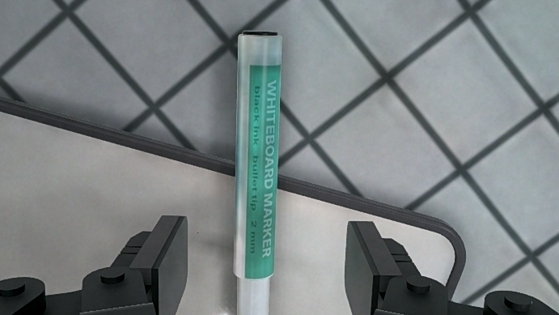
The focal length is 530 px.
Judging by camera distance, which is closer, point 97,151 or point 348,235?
point 348,235

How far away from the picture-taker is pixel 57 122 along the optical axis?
0.642 feet

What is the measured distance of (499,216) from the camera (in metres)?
0.21

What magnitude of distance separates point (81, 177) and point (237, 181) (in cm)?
6.2

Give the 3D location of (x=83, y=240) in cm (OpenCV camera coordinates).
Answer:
(-7.6, 3.2, 20.9)

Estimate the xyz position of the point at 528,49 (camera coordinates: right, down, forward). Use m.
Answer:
(0.092, -0.040, 0.197)

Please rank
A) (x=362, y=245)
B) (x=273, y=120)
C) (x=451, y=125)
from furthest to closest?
(x=451, y=125), (x=273, y=120), (x=362, y=245)

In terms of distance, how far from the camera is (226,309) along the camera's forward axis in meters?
0.22

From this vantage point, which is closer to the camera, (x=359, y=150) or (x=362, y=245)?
(x=362, y=245)

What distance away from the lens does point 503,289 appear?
0.727 feet

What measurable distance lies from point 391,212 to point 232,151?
0.213 feet

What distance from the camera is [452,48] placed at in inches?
7.75

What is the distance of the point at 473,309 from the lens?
115mm

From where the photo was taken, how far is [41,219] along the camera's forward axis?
207 mm

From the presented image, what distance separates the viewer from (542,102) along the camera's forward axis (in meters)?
0.20

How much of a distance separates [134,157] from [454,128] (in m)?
0.12

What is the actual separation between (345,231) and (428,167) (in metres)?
0.04
